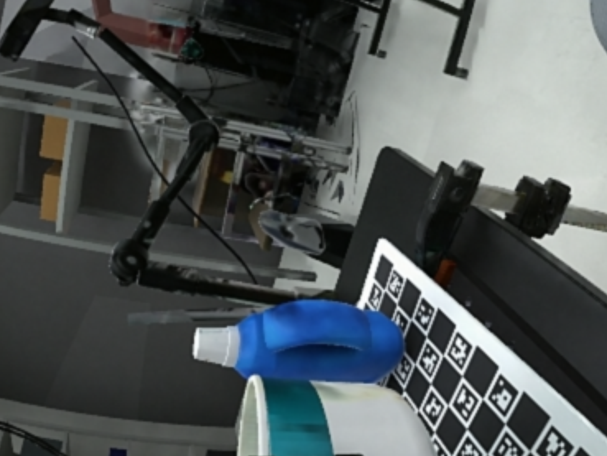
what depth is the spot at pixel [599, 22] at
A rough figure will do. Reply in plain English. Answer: 44 centimetres, roughly.
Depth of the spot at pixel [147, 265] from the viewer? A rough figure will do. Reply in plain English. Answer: The depth is 46 centimetres.
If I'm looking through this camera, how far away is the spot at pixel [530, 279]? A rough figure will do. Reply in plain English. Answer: Depth: 26 centimetres.
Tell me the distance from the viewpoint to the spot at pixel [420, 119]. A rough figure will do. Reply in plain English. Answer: Roughly 181 centimetres.
